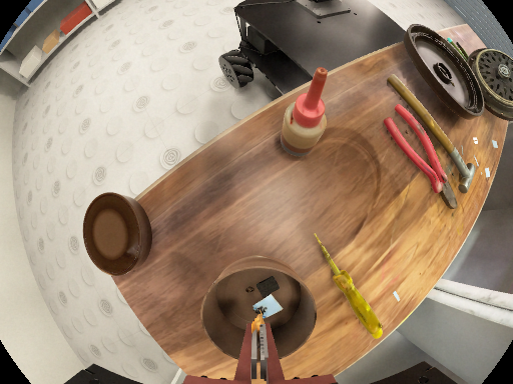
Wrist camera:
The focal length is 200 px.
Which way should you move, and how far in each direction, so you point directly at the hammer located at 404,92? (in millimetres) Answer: 219 mm right and 262 mm up
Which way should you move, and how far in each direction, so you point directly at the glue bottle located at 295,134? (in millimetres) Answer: 32 mm right and 157 mm up
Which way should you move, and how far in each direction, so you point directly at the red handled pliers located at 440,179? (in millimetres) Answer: 264 mm right and 131 mm up
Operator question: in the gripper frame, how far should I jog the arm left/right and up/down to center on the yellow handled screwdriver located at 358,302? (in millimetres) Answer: 112 mm right and 12 mm down
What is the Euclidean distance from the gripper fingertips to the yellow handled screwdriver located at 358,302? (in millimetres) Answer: 130 mm
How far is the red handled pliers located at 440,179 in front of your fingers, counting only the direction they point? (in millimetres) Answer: 71 mm
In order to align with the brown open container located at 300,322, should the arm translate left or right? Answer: right
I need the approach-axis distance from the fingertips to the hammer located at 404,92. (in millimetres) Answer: 67 mm
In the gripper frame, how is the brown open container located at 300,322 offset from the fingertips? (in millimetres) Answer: 42 mm right, 20 mm down and 51 mm forward
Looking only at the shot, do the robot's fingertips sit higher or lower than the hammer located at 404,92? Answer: lower
